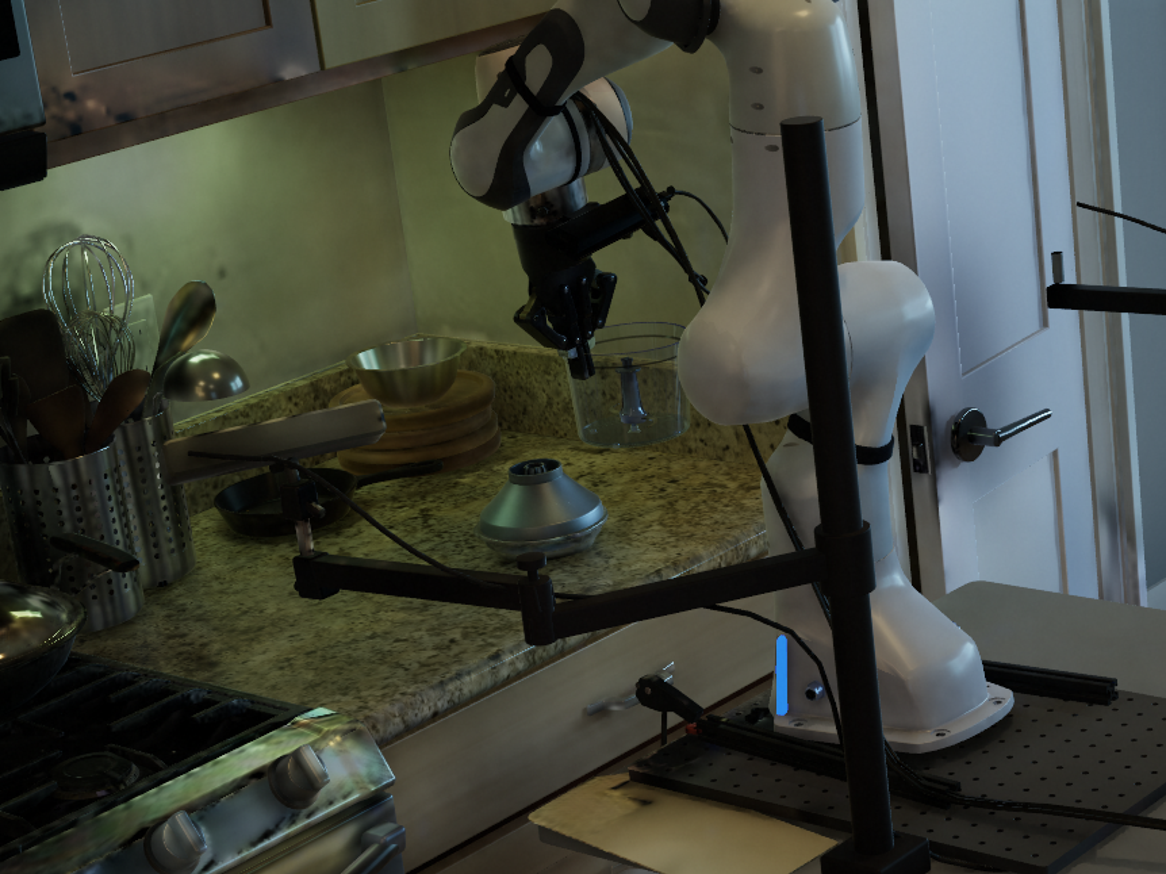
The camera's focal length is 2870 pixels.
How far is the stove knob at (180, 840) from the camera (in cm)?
238.3
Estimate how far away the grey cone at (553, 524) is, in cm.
292.4
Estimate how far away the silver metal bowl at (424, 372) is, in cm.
324.3
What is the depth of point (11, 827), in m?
2.37
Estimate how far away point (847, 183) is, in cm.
238.3
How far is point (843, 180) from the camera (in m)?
2.38
